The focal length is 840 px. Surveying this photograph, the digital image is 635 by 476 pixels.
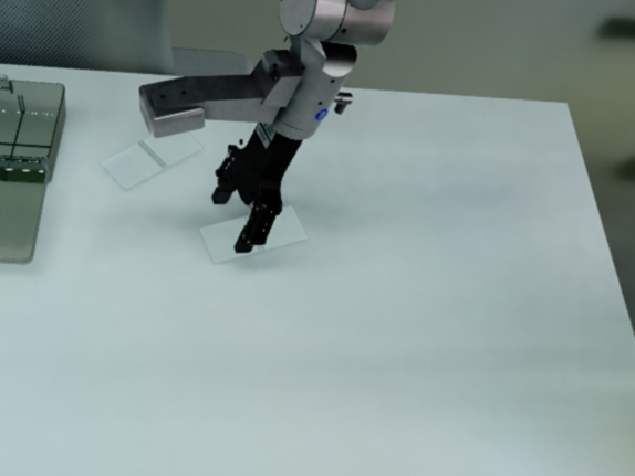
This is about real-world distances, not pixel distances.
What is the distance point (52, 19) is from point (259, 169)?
1.394 feet

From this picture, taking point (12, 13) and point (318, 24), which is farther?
point (12, 13)

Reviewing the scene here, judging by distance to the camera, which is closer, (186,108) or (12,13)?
(186,108)

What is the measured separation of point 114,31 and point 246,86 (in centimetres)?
38.6

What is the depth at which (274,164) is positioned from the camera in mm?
808

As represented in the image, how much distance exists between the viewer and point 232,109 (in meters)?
0.736

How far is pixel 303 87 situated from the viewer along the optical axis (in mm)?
742

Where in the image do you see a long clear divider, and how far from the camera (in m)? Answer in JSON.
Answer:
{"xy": [184, 146], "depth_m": 0.987}

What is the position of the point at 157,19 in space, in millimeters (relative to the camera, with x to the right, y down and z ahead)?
(-196, -269, 1035)

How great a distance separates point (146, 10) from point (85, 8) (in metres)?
0.081

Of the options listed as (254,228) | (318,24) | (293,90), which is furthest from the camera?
(254,228)

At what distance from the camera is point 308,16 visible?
690 millimetres

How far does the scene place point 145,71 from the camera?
42.49 inches

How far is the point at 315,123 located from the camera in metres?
0.775

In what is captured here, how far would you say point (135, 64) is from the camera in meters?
1.076

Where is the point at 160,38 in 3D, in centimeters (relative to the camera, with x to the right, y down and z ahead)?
(-19.4, -24.8, 104.6)

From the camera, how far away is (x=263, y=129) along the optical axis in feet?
2.652

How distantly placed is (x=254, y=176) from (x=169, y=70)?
0.316 m
